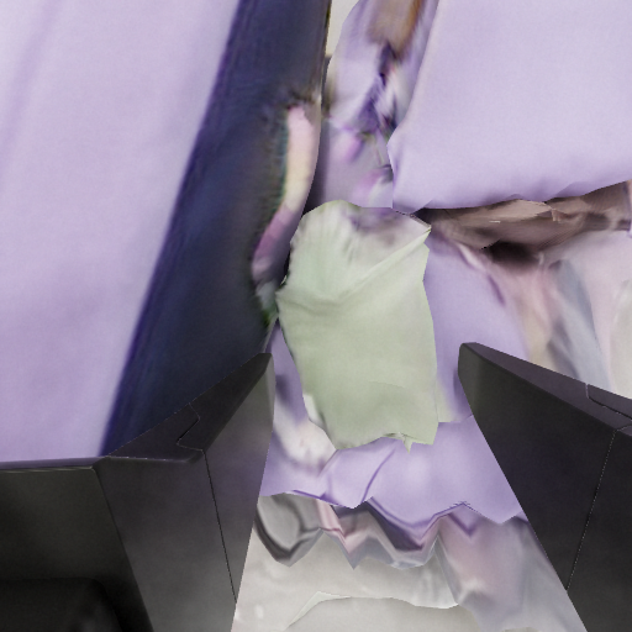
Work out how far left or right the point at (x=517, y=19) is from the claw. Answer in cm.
It's 5.4 centimetres to the right.
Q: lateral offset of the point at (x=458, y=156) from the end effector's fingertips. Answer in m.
Probably 0.030 metres to the right.
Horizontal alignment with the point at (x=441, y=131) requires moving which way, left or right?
It's right for the point at (x=441, y=131).
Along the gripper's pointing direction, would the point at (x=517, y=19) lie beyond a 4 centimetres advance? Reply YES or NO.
YES
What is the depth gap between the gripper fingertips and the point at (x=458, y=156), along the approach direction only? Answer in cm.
3.2 centimetres forward.
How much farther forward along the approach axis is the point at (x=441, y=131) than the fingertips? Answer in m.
0.037 metres or so.
